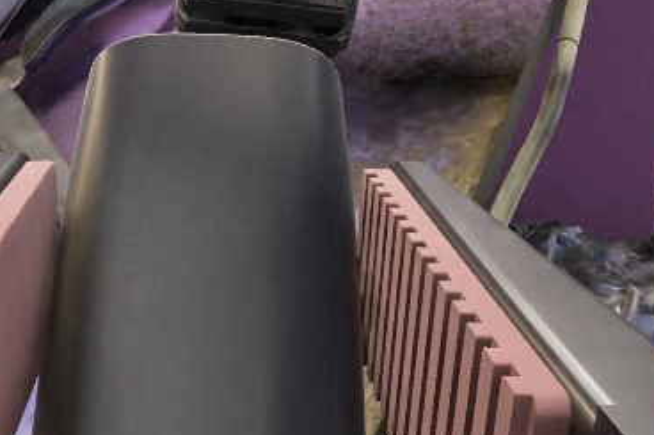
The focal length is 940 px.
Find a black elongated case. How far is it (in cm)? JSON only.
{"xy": [207, 421], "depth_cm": 8.5}
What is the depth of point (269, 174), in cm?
10.6
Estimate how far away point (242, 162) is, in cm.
10.7
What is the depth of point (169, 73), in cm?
12.0
